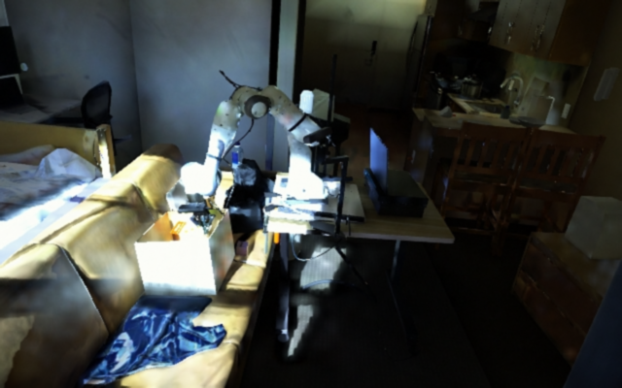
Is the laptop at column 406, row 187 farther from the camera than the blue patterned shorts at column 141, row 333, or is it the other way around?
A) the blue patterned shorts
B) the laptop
B

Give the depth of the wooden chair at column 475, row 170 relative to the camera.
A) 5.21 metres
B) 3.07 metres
B

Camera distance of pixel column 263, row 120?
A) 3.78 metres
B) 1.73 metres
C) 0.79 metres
A

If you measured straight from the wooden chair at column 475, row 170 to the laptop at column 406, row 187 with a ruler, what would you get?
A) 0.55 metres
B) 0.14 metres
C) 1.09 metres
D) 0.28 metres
C

